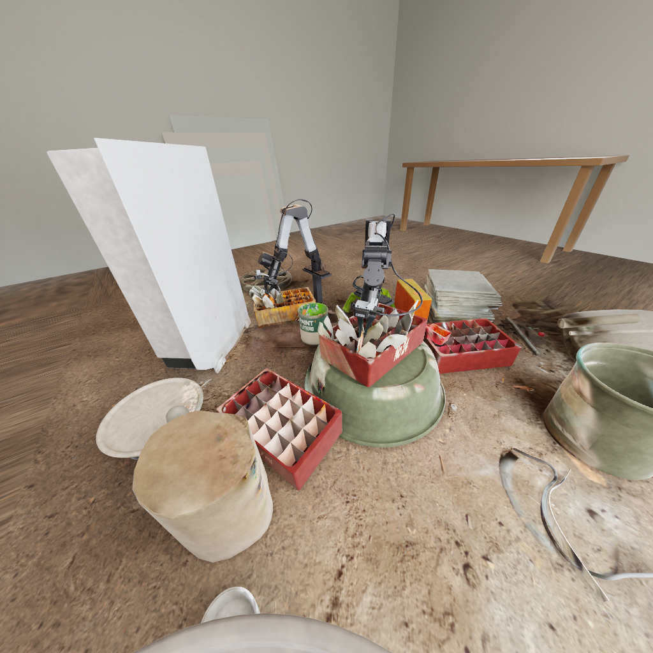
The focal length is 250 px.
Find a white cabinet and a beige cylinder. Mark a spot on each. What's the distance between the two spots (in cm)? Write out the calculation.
White cabinet: pixel (166, 230), depth ≈ 85.5 cm
Beige cylinder: pixel (201, 509), depth ≈ 49.4 cm
Offset across the image ≈ 74.7 cm
Depth offset = 85.5 − 49.4 = 36.1 cm
Distance = √(offset across the image² + depth offset²) = √(74.7² + 36.1²) = 83.0 cm
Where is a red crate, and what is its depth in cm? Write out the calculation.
Location: (279, 417)
Edges: (244, 385), (325, 455)
Size in the image = √((325 − 244)² + (455 − 385)²) = 107 px
Physical size ≈ 38.6 cm
Distance = focal length × physical size / size in the image = 250 × 38.6 / 107 = 90.2 cm
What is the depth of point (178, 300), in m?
0.917
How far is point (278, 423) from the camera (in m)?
0.887
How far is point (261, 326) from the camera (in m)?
1.506
